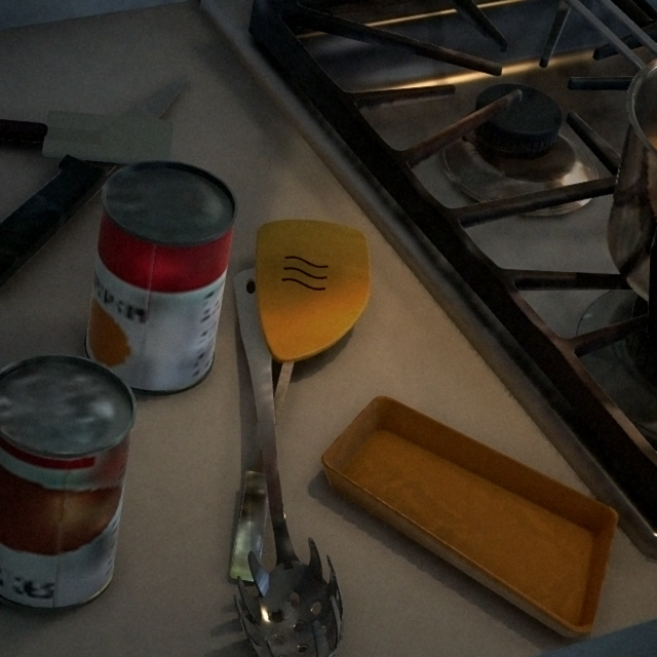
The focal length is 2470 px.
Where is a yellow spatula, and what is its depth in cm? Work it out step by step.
Position in the image: (334, 296)
Edges: (260, 324), (354, 324)
Apparent span = 354 − 260 = 94 px
Physical span ≈ 5.6 cm
Depth = focal length × physical span ÷ apparent span = 2470 × 5.6 ÷ 94 = 147.1 cm
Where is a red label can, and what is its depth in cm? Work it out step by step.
Position in the image: (136, 271)
Edges: (147, 395), (174, 161)
Apparent span = √((174 − 147)² + (395 − 161)²) = 236 px
Physical span ≈ 13.4 cm
Depth = focal length × physical span ÷ apparent span = 2470 × 13.4 ÷ 236 = 140.2 cm
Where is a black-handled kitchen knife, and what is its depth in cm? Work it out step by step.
Position in the image: (67, 188)
Edges: (30, 197), (61, 228)
Apparent span = √((61 − 30)² + (228 − 197)²) = 44 px
Physical span ≈ 2.7 cm
Depth = focal length × physical span ÷ apparent span = 2470 × 2.7 ÷ 44 = 151.6 cm
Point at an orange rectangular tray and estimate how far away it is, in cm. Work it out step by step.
Position in the image: (552, 568)
Edges: (352, 421), (603, 582)
Apparent span = √((603 − 352)² + (582 − 421)²) = 298 px
Physical span ≈ 17.1 cm
Depth = focal length × physical span ÷ apparent span = 2470 × 17.1 ÷ 298 = 141.7 cm
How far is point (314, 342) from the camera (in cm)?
143.9
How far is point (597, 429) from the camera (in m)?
1.409
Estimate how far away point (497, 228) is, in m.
1.644
